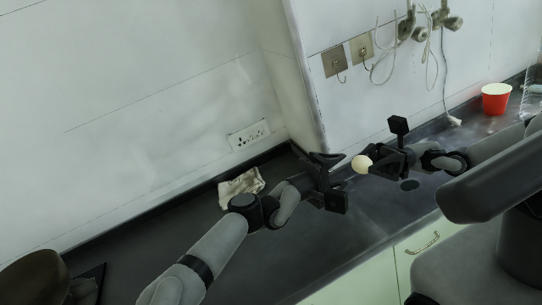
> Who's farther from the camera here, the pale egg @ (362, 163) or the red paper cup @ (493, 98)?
the red paper cup
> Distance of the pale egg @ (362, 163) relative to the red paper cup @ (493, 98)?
565 millimetres
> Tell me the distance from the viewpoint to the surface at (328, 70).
730 millimetres
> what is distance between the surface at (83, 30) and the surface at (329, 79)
655 millimetres
